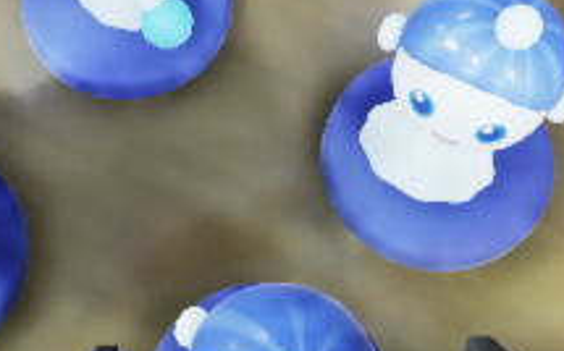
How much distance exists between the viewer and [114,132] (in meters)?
0.159

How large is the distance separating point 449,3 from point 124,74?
0.222 feet

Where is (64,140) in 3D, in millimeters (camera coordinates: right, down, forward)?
(-45, -7, 157)

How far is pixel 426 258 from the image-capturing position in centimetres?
14.8

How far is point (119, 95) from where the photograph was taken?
15.9 cm

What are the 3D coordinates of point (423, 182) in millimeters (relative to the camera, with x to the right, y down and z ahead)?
(26, 1, 145)

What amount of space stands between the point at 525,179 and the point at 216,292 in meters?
0.063

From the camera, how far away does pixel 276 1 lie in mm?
173

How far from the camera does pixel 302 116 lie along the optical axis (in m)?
0.163

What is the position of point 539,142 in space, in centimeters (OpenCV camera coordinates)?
(5.0, -0.6, 15.7)

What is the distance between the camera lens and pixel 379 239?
148 mm

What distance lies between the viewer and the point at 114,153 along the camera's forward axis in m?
0.157

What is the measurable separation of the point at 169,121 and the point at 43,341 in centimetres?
5.0

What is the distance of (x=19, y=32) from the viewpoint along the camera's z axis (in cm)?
16.5

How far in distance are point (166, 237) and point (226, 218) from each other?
0.012m

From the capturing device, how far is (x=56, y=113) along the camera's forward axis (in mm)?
159
